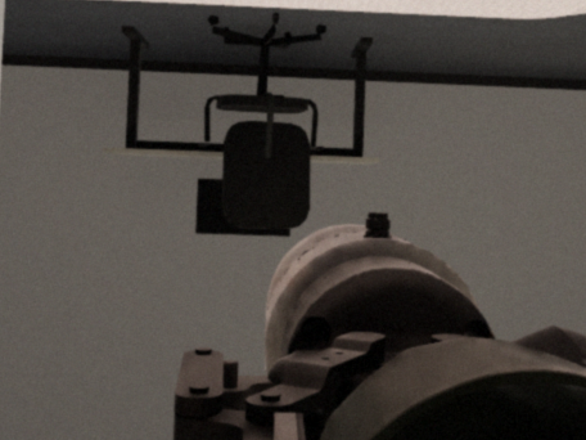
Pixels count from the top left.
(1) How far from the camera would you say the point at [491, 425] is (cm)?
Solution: ~20.2 cm.
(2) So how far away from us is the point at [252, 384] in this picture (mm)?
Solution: ~268 mm.
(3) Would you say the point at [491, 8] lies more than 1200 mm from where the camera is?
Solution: Nope.
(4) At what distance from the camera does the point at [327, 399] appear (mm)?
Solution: ~234 mm.
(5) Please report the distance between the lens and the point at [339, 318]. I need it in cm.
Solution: ~29.4 cm.
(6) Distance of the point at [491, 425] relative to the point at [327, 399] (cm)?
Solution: ~4.8 cm.
